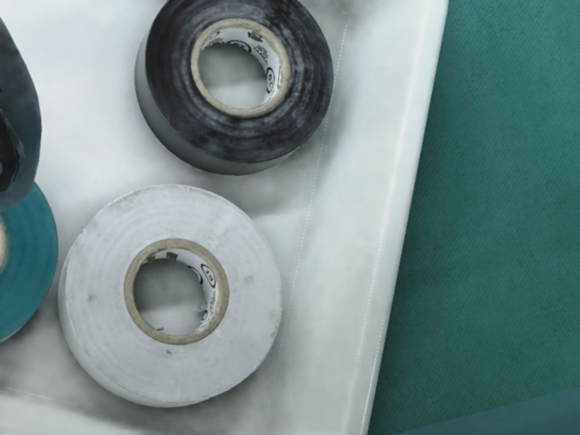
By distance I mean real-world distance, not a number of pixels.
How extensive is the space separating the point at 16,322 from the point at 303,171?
0.411ft

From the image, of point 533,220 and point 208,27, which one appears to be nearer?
point 208,27

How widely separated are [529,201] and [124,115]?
162 millimetres

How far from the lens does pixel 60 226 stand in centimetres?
51.9

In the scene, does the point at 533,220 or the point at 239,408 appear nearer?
the point at 239,408

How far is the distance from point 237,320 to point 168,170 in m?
0.06

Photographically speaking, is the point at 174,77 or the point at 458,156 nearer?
the point at 174,77

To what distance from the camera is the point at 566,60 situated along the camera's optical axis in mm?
595

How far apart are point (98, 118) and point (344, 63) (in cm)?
9.8

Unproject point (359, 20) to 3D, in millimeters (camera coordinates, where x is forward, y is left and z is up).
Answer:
(564, -27, 75)

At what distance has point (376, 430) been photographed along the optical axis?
53.8cm

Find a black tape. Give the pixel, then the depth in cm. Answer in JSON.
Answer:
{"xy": [164, 54], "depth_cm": 52.3}

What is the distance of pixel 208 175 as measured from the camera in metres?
0.54

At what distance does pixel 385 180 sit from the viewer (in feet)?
1.70

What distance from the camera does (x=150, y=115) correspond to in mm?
529

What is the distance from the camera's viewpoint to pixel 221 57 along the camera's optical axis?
551 mm

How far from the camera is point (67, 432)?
0.48 m

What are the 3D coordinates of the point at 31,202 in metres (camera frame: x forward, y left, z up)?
(0.498, 0.088, 0.005)

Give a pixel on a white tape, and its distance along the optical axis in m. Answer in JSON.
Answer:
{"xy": [189, 366], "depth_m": 0.502}
